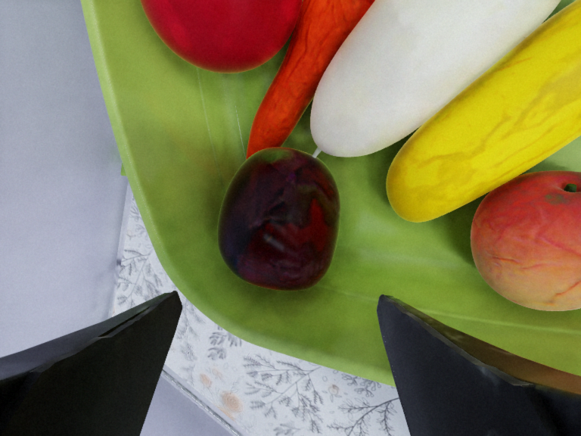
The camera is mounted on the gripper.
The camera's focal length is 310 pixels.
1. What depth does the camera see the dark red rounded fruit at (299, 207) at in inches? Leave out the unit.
6.5
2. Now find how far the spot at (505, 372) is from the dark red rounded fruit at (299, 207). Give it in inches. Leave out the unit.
4.5
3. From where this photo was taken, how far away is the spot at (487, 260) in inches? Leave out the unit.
5.7
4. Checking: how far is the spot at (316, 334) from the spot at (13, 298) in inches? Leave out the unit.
11.2
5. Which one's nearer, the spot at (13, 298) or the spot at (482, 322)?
spot at (482, 322)
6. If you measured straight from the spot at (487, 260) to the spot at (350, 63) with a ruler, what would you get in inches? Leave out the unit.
4.3
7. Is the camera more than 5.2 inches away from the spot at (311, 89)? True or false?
True.
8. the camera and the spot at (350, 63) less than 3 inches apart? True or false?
False.
